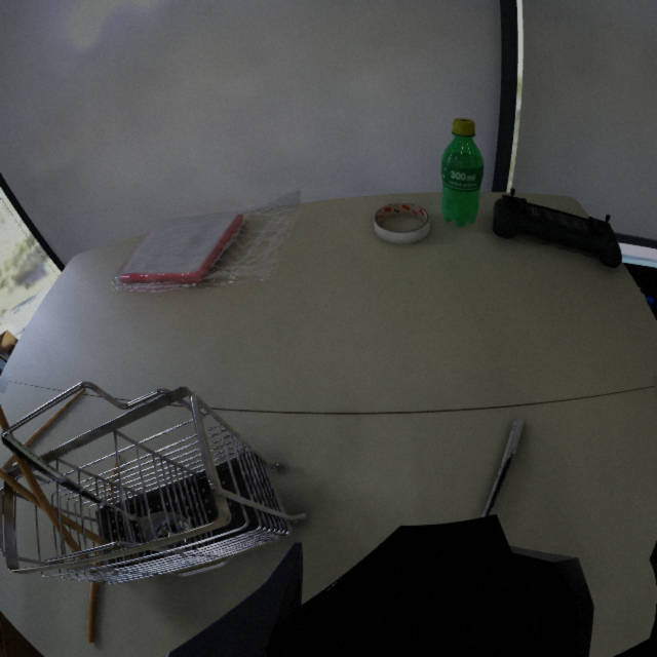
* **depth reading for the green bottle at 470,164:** 357 mm
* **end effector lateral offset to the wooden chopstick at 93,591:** Left by 256 mm
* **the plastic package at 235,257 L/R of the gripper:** Left
